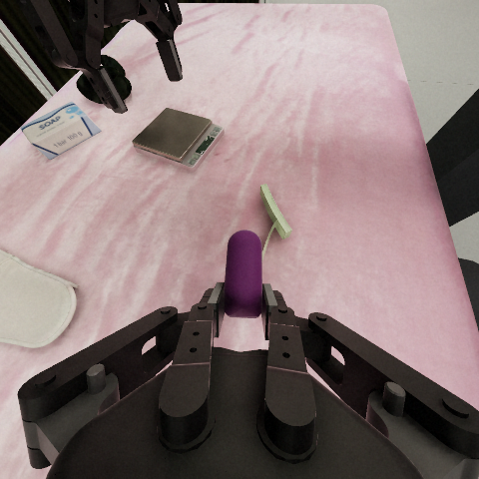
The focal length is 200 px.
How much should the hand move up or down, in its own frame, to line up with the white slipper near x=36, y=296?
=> Down by 1.2 inches
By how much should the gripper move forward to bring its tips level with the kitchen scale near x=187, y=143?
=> Approximately 7.1 inches
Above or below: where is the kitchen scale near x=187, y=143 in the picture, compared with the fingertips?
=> Above
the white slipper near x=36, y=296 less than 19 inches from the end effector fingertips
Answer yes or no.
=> Yes
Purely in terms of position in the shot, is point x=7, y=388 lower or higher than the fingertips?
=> Lower
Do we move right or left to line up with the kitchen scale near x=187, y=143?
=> Left
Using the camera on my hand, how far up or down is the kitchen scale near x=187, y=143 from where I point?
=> Up by 6.5 inches
